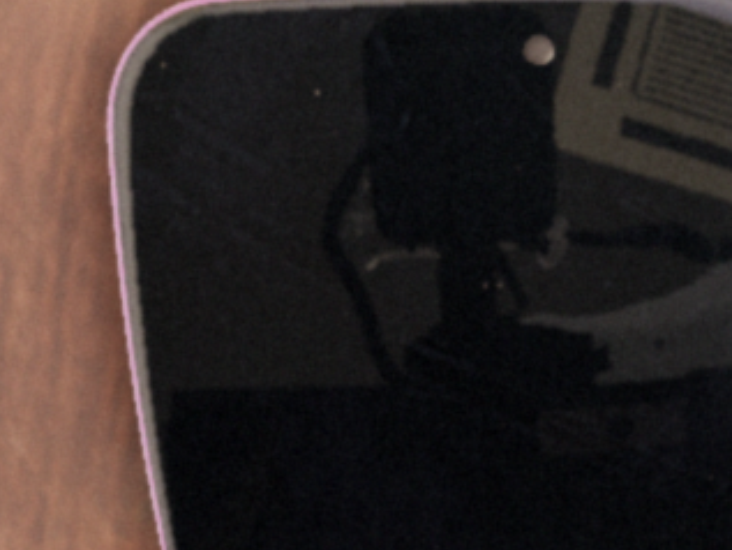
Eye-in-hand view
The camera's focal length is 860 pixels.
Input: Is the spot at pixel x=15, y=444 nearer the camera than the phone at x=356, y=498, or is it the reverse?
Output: phone at x=356, y=498
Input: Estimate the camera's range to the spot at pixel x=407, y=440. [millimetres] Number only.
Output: 87
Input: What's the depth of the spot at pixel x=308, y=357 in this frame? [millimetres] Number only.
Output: 87
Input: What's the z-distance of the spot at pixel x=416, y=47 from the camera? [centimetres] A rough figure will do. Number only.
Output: 8
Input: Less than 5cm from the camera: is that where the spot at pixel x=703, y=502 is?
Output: No.
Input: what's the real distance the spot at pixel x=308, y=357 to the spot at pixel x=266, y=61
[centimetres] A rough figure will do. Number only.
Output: 3
